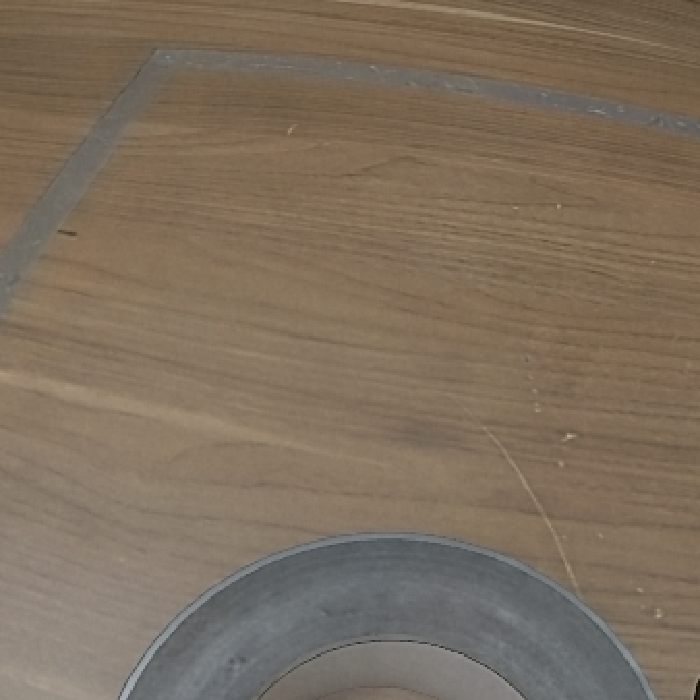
Operator: How much distance separates the camera from the surface at (148,121)?
Robot: Relative to the camera, the surface at (148,121) sits at a depth of 390 mm.
Operator: Is the surface at (493,618) in front of the surface at (645,264), as seen from the camera? Yes or no?
Robot: Yes
Operator: The surface at (500,438) vs the surface at (146,23): is the first one nearer the camera? Yes or no?
Robot: Yes
Operator: How far away does the surface at (346,626) sit from the point where this was shot?
Robot: The surface at (346,626) appears at a camera distance of 178 mm.
Operator: Distance, the surface at (363,371) to the surface at (645,264)?
Robot: Going straight from the surface at (363,371) to the surface at (645,264) covers 144 mm.
Operator: How far is the surface at (148,121) away from the surface at (493,618)?
Robot: The Euclidean distance from the surface at (148,121) to the surface at (493,618) measures 318 mm.
Operator: What's the straight distance from the surface at (146,23) over to the surface at (500,438)?
Robot: As the crow flies, the surface at (146,23) to the surface at (500,438) is 365 mm.
